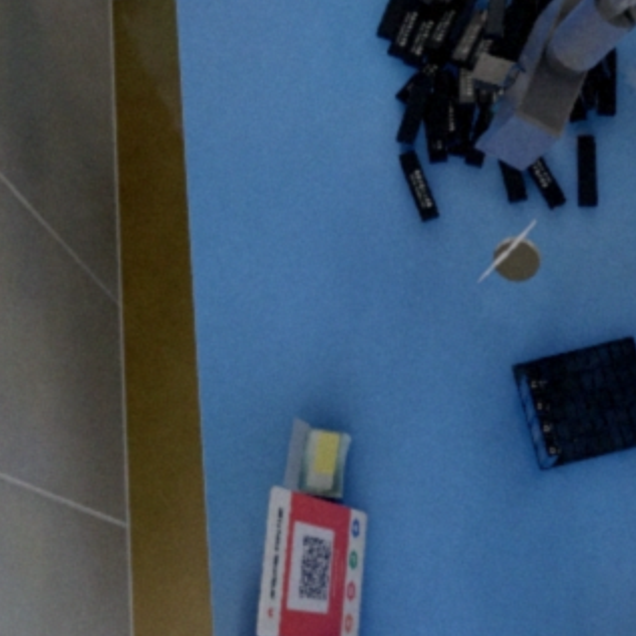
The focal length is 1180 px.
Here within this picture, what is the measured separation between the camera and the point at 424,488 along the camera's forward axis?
1149 millimetres

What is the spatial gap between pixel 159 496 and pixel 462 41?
1.124 meters

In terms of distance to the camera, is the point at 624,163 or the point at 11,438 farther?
the point at 11,438

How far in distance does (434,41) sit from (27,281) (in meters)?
0.714

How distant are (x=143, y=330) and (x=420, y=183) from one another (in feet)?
3.466

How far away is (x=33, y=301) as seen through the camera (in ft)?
5.520

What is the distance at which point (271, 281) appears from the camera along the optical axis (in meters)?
1.222

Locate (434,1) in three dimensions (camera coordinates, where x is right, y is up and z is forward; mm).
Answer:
(126, 344, 1265)

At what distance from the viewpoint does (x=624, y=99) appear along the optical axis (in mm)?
1239

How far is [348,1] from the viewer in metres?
1.302

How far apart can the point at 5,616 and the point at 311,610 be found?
1.850 ft

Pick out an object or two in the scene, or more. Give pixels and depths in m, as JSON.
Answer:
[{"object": "small packet", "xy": [309, 476], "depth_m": 1.135}, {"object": "black lighter", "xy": [420, 181], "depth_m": 1.223}, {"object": "black grid tray", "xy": [614, 404], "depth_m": 1.140}]

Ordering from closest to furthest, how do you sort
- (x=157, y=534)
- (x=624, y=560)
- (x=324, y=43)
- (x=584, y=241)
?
1. (x=624, y=560)
2. (x=584, y=241)
3. (x=324, y=43)
4. (x=157, y=534)

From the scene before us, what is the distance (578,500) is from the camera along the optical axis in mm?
1131

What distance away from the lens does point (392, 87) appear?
126.9 centimetres

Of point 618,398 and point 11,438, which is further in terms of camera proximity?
point 11,438

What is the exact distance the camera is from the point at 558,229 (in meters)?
1.207

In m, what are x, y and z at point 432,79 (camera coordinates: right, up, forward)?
(0.121, 0.253, 1.236)
